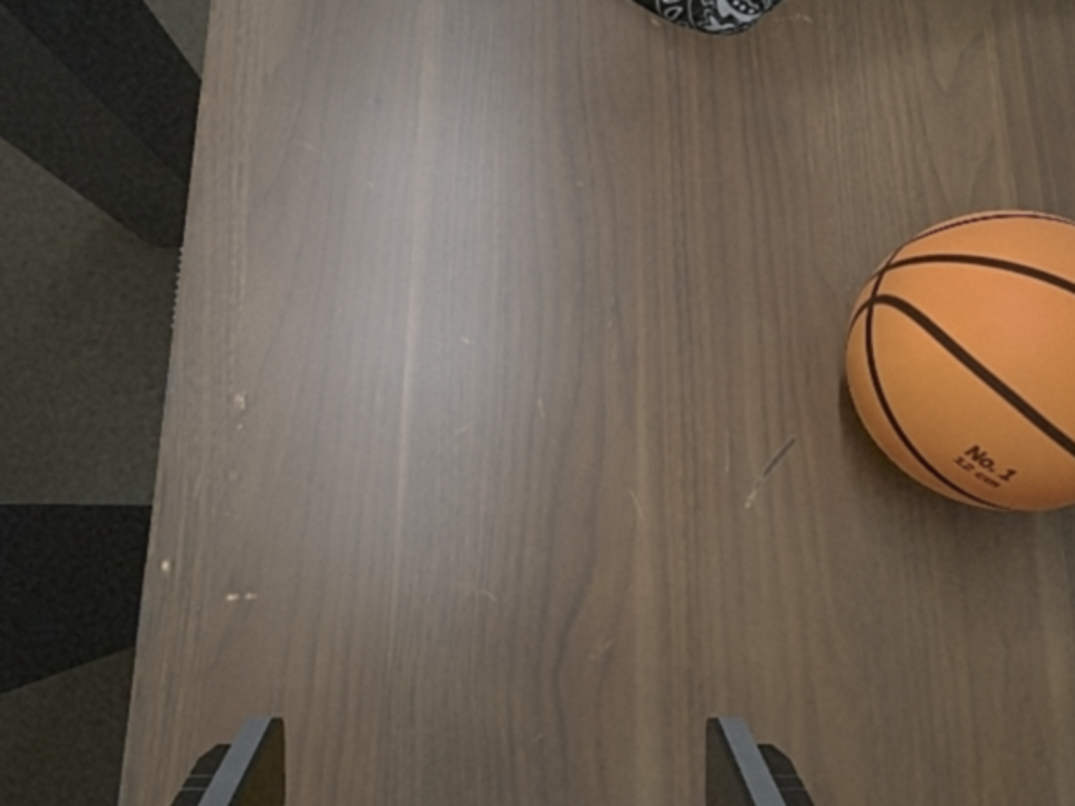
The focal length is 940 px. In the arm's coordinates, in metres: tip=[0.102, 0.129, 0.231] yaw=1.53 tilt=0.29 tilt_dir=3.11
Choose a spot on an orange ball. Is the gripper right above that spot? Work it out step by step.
Orange ball: pixel (946, 370)
Where the gripper would land: (505, 623)
Gap right in the image ≈ 0.156 m
Gap up in the image ≈ 0.095 m
Image right, in the arm's axes = (cos(yaw), sin(yaw)) = (cos(1.53), sin(1.53)) = (0.041, 0.999)
Image up, in the arm's axes = (-sin(yaw), cos(yaw)) = (-0.999, 0.041)
Move = gap right × image right + gap up × image up = 0.156 × (0.041, 0.999) + 0.095 × (-0.999, 0.041) = (-0.089, 0.160) m
Target = tip + move = (0.102, 0.129) + (-0.089, 0.160) = (0.013, 0.289) m
Length of the move = √((-0.089)² + 0.160²) = 0.183 m
Lined up (within 0.02 m)? 0.183 ≥ 0.02, so no
